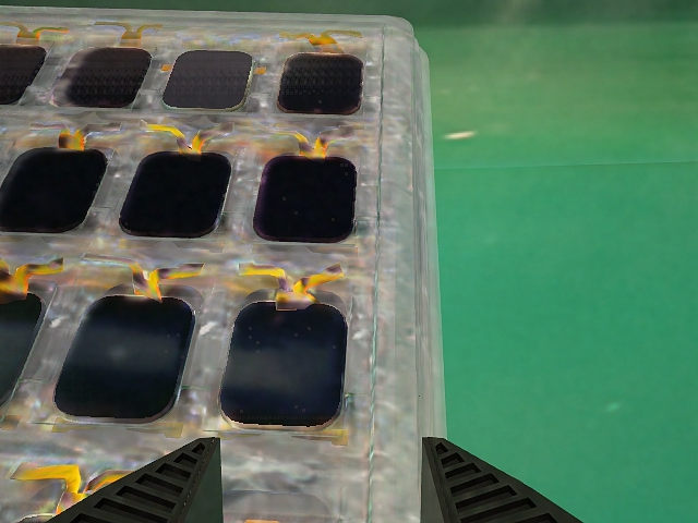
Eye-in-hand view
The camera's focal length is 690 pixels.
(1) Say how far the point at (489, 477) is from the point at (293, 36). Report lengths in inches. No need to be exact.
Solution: I get 10 inches.
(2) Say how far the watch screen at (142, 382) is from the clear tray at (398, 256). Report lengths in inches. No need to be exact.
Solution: I get 4 inches.
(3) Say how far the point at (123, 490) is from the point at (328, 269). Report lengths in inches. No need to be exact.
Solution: I get 5 inches.
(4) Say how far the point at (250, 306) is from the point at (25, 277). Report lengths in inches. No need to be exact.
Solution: I get 3 inches.
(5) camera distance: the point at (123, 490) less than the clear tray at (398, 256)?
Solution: yes
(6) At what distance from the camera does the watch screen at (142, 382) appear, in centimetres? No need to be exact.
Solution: It's roughly 20 centimetres from the lens.
